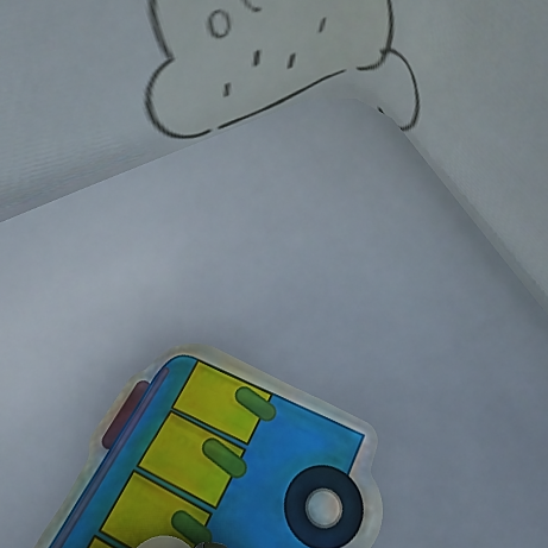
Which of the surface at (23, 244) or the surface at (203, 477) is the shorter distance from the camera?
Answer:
Of the surface at (23, 244) and the surface at (203, 477), the one in front from the camera's view is the surface at (203, 477).
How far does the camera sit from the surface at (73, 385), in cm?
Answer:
The camera's distance to the surface at (73, 385) comes out to 17.7 centimetres.
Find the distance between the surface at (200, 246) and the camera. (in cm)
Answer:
The scene depth at the surface at (200, 246) is 20.2 centimetres.
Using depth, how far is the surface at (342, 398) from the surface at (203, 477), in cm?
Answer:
The 3D distance between the surface at (342, 398) and the surface at (203, 477) comes to 8.2 centimetres.
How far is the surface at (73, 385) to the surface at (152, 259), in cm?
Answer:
As the crow flies, the surface at (73, 385) to the surface at (152, 259) is 5.1 centimetres.
